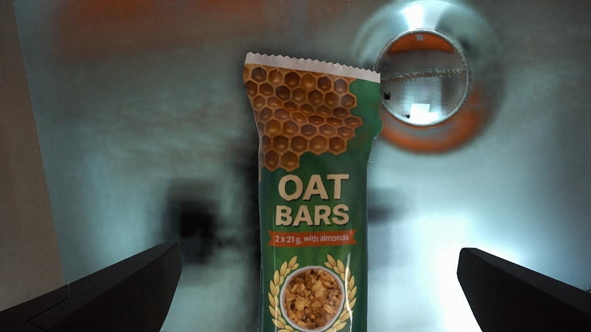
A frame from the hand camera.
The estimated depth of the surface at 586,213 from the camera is 15.5 centimeters.
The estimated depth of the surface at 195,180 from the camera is 14.4 centimeters.
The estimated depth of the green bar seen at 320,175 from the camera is 12.3 centimeters.
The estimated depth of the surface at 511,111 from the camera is 15.4 centimeters.
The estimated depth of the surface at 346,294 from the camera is 12.4 centimeters.
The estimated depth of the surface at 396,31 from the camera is 15.8 centimeters.
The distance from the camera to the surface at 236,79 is 14.5 centimeters.
